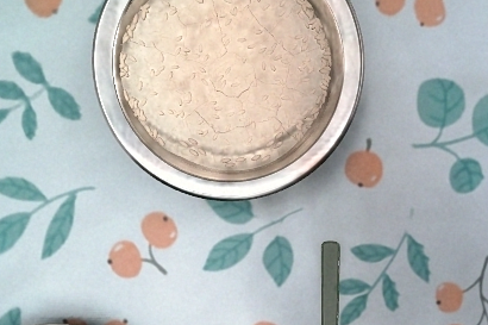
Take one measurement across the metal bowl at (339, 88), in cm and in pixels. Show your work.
Real span ≈ 13.5 cm
Edges: (92, 76), (363, 76)
Span in the image = 363 − 92 = 271 px
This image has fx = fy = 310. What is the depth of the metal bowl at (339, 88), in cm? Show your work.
Distance from the camera = focal length × real span ÷ span in the image = 310 × 13.5 ÷ 271 = 15.4 cm
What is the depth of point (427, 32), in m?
0.193
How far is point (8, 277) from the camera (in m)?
0.200
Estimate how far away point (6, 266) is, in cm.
20.0
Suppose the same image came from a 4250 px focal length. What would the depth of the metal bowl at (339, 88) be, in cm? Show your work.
Distance from the camera = focal length × real span ÷ span in the image = 4250 × 13.5 ÷ 271 = 211.7 cm
